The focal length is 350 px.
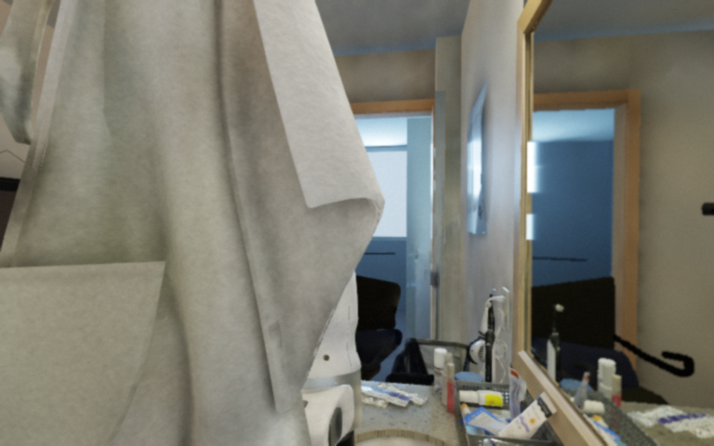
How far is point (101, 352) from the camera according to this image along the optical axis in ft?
0.437

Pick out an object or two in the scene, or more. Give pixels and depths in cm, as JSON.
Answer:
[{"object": "white squeeze tube", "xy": [528, 426], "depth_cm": 65.1}, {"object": "small white container", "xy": [490, 396], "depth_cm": 83.8}, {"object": "electric toothbrush", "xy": [492, 356], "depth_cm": 89.1}]

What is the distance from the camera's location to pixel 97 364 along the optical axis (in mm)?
134

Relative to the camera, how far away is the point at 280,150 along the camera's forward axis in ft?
0.558

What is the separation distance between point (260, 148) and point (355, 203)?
0.059 meters

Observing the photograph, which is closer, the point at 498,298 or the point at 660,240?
the point at 660,240

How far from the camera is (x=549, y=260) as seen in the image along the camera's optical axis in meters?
0.711

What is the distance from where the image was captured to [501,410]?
855mm

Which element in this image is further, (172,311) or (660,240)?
(660,240)

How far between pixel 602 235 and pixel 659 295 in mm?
136

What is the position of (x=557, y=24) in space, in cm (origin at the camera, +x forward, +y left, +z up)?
(68.3, -39.0, 38.7)

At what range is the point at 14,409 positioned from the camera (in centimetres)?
13.5

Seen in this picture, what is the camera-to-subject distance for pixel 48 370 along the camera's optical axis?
13.4 cm

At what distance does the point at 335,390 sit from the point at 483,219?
121.4 centimetres

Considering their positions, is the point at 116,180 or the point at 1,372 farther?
the point at 116,180

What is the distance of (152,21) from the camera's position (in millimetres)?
160

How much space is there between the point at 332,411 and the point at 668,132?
44.4cm

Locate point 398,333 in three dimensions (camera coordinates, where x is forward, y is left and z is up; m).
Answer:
(2.076, -0.245, -0.653)
